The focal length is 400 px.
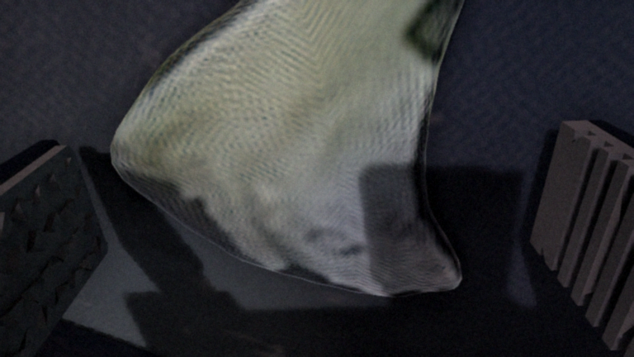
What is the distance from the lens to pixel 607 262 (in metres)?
0.055

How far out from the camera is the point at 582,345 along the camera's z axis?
109 millimetres

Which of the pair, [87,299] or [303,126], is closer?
[303,126]

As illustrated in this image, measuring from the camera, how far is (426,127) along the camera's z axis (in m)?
0.067

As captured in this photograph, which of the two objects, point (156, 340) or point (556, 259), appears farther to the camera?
point (156, 340)

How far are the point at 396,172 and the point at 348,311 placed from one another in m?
0.046

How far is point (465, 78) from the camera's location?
0.219 ft

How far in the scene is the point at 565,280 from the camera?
0.213 feet

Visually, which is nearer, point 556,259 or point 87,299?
point 556,259

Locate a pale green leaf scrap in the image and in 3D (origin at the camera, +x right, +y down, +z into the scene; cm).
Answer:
(270,99), at (-0.7, -1.2, 6.2)

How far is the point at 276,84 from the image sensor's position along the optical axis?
6.1cm

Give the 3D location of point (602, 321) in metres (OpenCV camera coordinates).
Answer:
(0.041, 0.020, 0.058)

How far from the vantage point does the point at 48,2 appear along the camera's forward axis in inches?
2.38

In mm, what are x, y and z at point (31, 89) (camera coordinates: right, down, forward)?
(-48, -15, 68)

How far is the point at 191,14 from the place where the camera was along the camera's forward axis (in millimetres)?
61

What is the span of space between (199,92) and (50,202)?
1.11 inches

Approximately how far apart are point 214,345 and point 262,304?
2.2 cm

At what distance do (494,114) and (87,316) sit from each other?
0.347 feet
